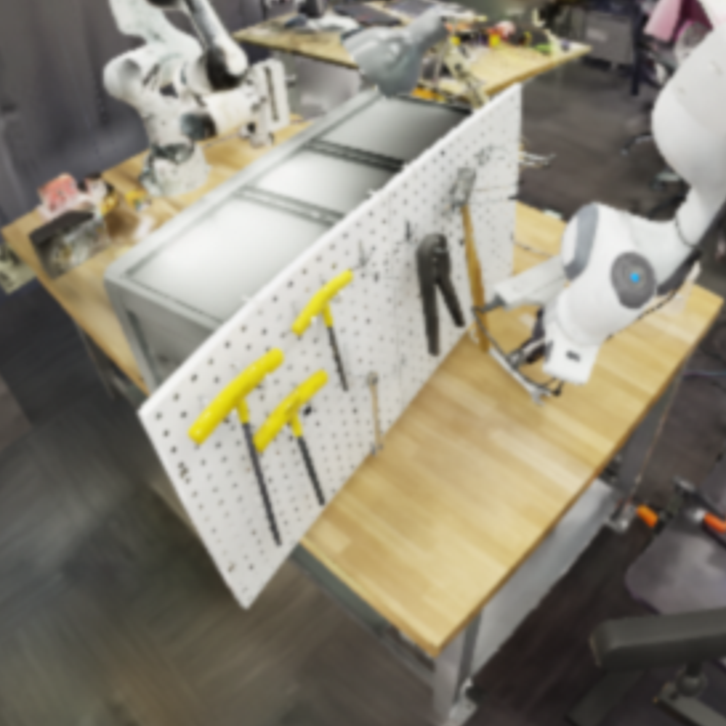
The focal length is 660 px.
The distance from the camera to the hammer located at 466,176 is 0.9 m.
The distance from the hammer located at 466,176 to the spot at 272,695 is 1.2 m.
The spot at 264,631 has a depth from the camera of 1.6 m.
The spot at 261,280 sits 0.7 m from the camera.
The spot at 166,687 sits 1.5 m from the camera.
